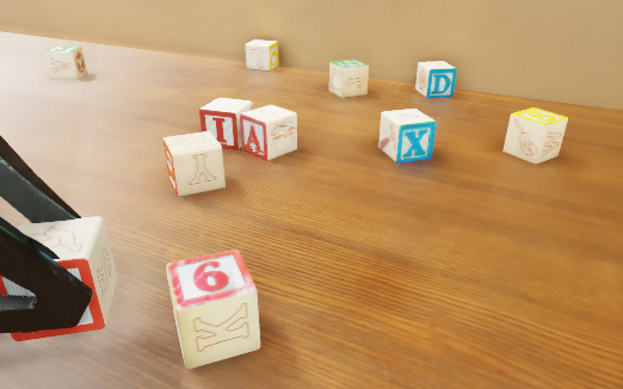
Looking through the camera, the point at (612, 62) is about 45.5 cm away.
Looking through the camera, the cream block at (219, 316) is about 17.6 cm away.
Looking through the camera, the white block at (266, 53) is about 57.2 cm away.
Looking through the camera, the point at (205, 13) is about 62.2 cm away.
Looking through the camera, the yellow topped block at (542, 137) is about 33.9 cm away.
Looking through the camera, the point at (520, 353) is about 18.8 cm away.
The distance of the white block at (266, 53) from the cream block at (219, 316) is about 44.8 cm.
